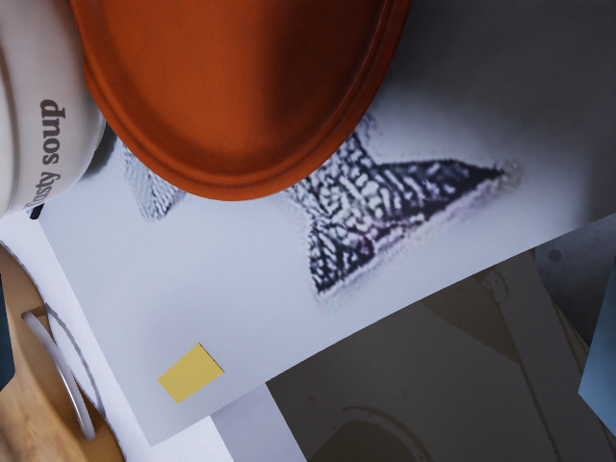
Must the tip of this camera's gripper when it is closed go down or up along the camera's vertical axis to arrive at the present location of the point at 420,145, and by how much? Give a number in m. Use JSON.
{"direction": "up", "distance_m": 0.032}

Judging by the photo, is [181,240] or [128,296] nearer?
[181,240]

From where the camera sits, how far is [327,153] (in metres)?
0.128

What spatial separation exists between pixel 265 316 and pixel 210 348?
0.046 meters

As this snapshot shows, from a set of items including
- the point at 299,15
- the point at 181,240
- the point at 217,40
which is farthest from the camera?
the point at 181,240

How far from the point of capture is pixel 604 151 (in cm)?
10.7

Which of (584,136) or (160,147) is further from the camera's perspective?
(160,147)

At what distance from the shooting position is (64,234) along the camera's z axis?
287 mm

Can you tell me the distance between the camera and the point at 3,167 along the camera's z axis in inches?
6.85

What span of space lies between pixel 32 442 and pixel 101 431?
0.088 m

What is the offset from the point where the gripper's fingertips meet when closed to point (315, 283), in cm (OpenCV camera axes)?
(0.3, 0.9, 10.3)

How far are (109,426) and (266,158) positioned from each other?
262 mm

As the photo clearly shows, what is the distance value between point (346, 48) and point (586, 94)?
0.188ft

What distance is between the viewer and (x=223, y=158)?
16.8 centimetres

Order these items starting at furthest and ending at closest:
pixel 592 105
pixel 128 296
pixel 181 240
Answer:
pixel 128 296, pixel 181 240, pixel 592 105

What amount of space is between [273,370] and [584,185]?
0.135 m

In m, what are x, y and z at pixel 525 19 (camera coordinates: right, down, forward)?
(0.047, -0.046, 0.109)

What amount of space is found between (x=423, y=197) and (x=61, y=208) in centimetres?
22.3

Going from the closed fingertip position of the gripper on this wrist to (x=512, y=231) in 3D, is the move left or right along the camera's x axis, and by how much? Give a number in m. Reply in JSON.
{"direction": "right", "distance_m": 0.051}

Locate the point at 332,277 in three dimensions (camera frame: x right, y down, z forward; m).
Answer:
(0.008, 0.016, 0.166)

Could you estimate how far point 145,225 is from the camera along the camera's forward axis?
229 mm

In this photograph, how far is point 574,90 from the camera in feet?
0.351

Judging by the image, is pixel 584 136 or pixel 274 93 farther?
pixel 274 93

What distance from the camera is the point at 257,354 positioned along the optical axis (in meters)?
0.205

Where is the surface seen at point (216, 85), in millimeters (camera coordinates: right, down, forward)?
(-30, -47, 162)

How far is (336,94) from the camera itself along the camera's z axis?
134 millimetres

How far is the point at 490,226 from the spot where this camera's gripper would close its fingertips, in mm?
75
